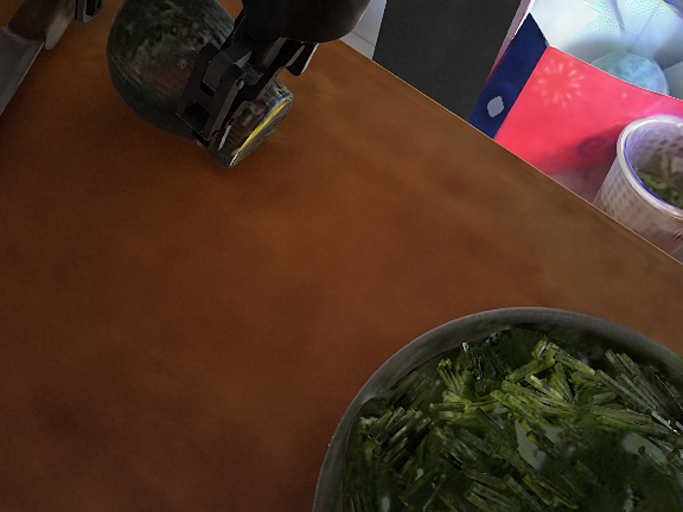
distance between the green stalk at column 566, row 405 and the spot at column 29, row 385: 30 cm
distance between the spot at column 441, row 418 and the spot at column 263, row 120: 23 cm
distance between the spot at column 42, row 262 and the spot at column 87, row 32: 21 cm
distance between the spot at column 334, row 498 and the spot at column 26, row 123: 35 cm
